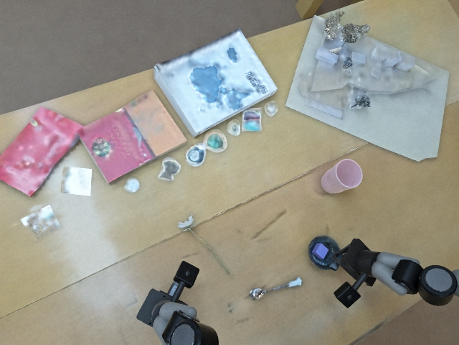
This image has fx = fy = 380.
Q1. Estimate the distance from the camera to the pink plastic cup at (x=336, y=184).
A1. 1000 millimetres

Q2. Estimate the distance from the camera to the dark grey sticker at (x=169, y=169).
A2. 988 millimetres

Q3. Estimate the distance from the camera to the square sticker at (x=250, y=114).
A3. 1084 millimetres

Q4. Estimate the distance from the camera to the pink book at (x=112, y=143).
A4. 952 millimetres

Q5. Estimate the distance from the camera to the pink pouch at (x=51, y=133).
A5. 936 millimetres

